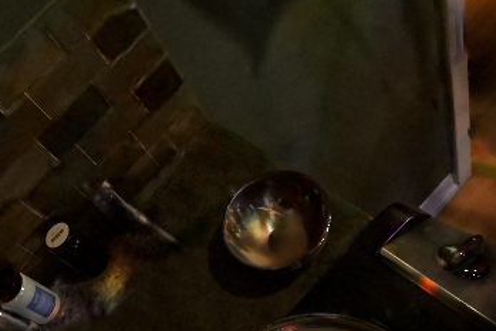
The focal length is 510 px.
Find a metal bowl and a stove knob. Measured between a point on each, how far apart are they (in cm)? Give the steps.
Metal bowl: pixel (284, 242), depth ≈ 61.0 cm
Stove knob: pixel (459, 263), depth ≈ 50.7 cm
Difference in the image plane ≈ 15.3 cm
Depth difference = 61.0 - 50.7 = 10.3 cm
Distance = √(difference in the image plane² + depth difference²) = √(15.3² + 10.3²) = 18.4 cm
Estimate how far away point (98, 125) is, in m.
0.659
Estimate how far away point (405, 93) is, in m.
1.100
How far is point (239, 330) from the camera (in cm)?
57.9
